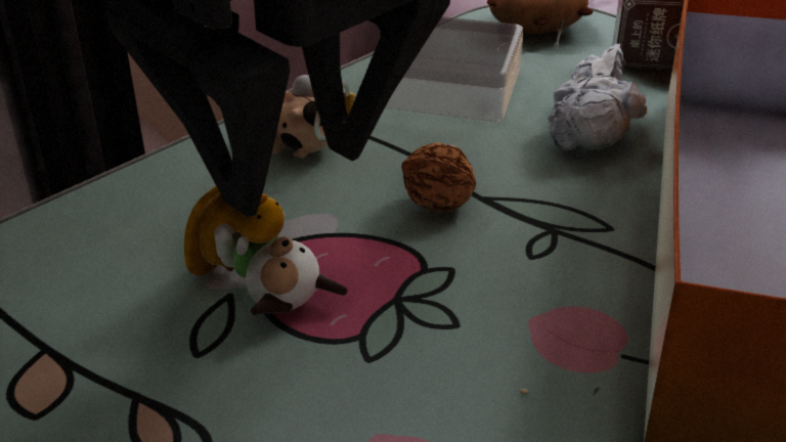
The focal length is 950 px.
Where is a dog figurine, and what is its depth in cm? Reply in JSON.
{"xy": [269, 277], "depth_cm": 34.6}
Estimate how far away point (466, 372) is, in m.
0.336
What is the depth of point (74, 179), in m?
0.753
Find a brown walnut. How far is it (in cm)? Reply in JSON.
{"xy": [453, 184], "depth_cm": 40.2}
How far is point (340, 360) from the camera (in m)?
0.341
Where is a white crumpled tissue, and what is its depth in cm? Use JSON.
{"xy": [600, 116], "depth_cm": 43.9}
